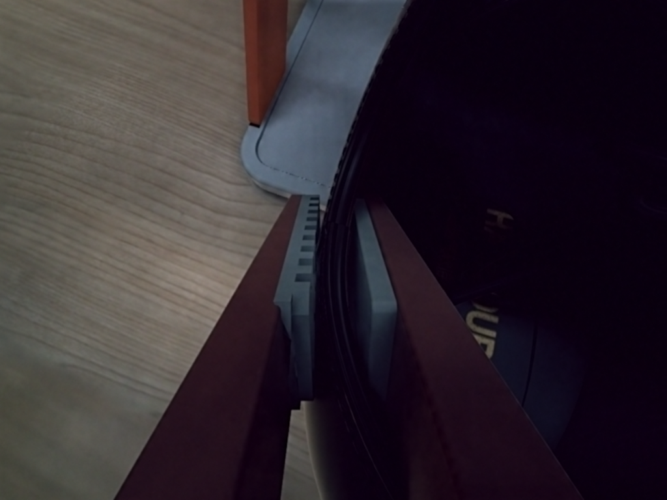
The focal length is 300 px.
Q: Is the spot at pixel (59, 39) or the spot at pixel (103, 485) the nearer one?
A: The spot at pixel (103, 485).
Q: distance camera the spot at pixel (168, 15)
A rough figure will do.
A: 19 centimetres.
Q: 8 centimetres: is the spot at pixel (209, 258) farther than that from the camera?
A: Yes.
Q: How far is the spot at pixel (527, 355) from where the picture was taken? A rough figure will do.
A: 8 centimetres.
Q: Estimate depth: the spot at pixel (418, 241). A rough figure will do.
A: 10 centimetres.
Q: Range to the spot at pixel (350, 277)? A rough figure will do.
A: 9 centimetres.
